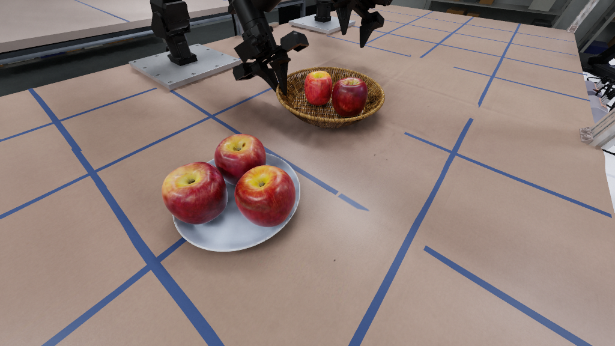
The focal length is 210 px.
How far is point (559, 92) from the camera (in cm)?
61.5
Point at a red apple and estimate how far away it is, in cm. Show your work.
Position in the image: (276, 200)
Opposite edges: (244, 173), (287, 216)
Span in pixels = sqrt((287 - 244)^2 + (216 - 173)^2) = 61 px
Real span ≈ 8.0 cm
Distance = focal length * real span / span in pixels = 210 * 8.0 / 61 = 27.5 cm
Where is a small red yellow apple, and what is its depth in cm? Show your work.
Position in the image: (322, 94)
Opposite edges: (304, 88), (332, 88)
Span in pixels = 332 - 304 = 28 px
Real span ≈ 6.3 cm
Distance = focal length * real span / span in pixels = 210 * 6.3 / 28 = 47.2 cm
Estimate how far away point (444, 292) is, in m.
0.250
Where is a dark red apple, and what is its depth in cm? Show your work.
Position in the image: (354, 97)
Opposite edges: (349, 77), (349, 116)
Span in pixels = 116 - 77 = 39 px
Real span ≈ 8.2 cm
Distance = focal length * real span / span in pixels = 210 * 8.2 / 39 = 44.2 cm
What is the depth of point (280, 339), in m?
0.218
